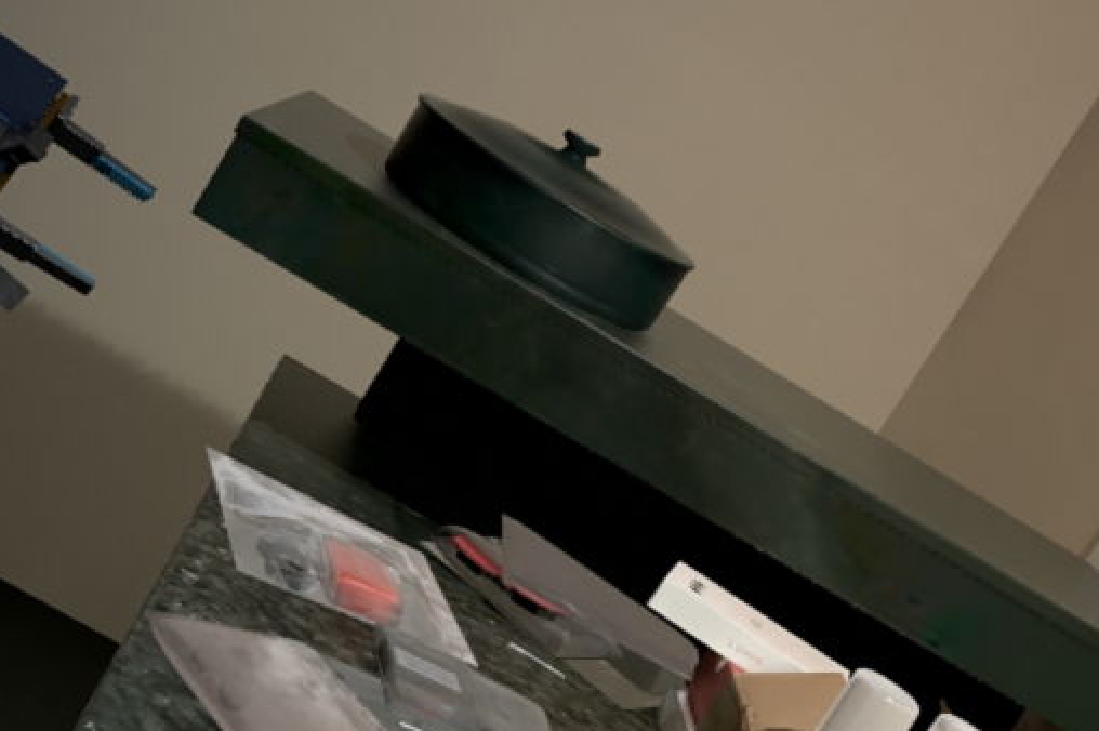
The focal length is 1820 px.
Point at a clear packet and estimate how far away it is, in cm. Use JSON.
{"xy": [297, 533], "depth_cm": 137.9}
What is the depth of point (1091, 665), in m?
1.56
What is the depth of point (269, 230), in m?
1.45
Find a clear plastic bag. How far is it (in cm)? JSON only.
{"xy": [470, 710], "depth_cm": 126.1}
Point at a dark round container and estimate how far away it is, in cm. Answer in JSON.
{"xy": [457, 174], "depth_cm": 148.5}
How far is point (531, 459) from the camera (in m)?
1.89
